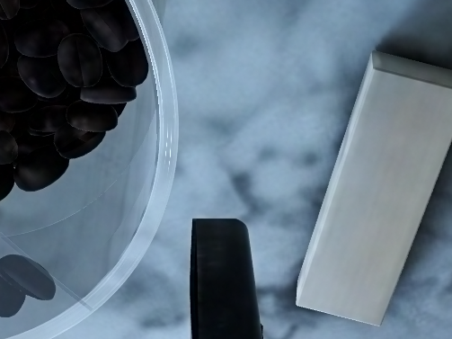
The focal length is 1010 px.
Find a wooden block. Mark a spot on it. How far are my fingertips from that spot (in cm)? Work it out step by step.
Where the fingertips would meet: pixel (83, 281), depth ~ 12.9 cm
Wooden block: pixel (372, 257), depth ~ 28.1 cm
Ahead = object depth - fingertip depth = 28.1 - 12.9 = 15.2 cm
Right of the fingertips ~ 6.2 cm
Down from the fingertips ~ 0.5 cm
Straight-line distance = sqrt(ahead**2 + right**2 + down**2) = sqrt(15.2**2 + 6.2**2 + 0.5**2) = 16.4 cm
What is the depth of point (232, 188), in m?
0.292
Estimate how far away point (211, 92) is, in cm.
27.8
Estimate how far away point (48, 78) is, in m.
0.188
